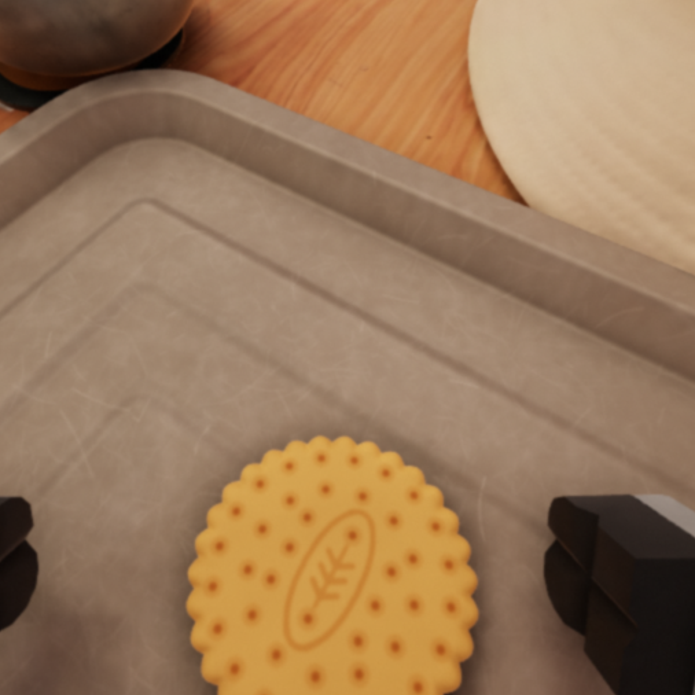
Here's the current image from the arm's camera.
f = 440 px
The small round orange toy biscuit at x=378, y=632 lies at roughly 6.7 cm from the camera.
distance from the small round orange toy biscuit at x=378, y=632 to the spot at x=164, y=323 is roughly 8.1 cm
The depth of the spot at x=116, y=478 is 8.7 cm.
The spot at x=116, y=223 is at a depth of 12.0 cm.
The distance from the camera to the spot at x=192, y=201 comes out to 12.6 cm.
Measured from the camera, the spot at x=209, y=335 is 10.5 cm away.
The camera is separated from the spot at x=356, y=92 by 15.5 cm.
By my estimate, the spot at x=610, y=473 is 9.1 cm from the camera.
